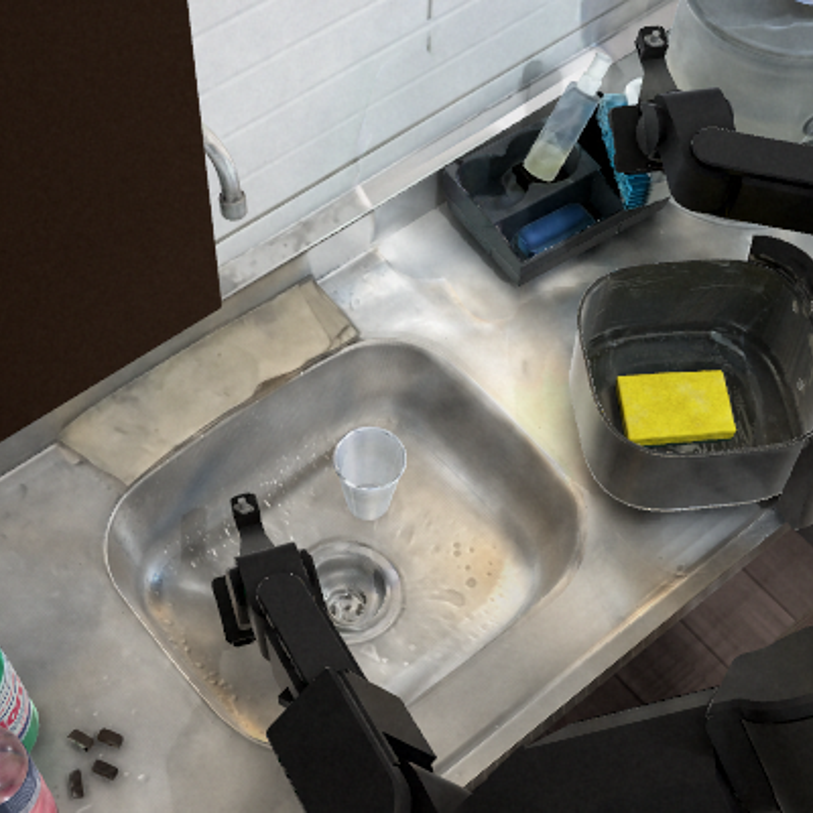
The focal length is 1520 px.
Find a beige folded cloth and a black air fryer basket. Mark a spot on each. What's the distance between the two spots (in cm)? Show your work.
Beige folded cloth: at (161, 397), depth: about 156.3 cm
Black air fryer basket: at (781, 431), depth: about 157.6 cm
Gap in the image plane: about 64.3 cm
Depth gap = 157.6 - 156.3 = 1.3 cm
Distance = sqrt(gap in the image plane^2 + depth gap^2) = sqrt(64.3^2 + 1.3^2) = 64.3 cm
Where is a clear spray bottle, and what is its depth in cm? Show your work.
Location: (549, 159)
Opposite edges: (536, 176), (584, 91)
Size in the image = sqrt((584 - 536)^2 + (176 - 91)^2) = 98 px
Actual size: about 10.9 cm
Distance from the camera = focal length * actual size / size in the image = 1520 * 10.9 / 98 = 169.1 cm
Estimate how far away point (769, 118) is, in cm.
162.0
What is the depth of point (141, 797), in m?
1.343
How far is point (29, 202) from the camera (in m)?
0.775
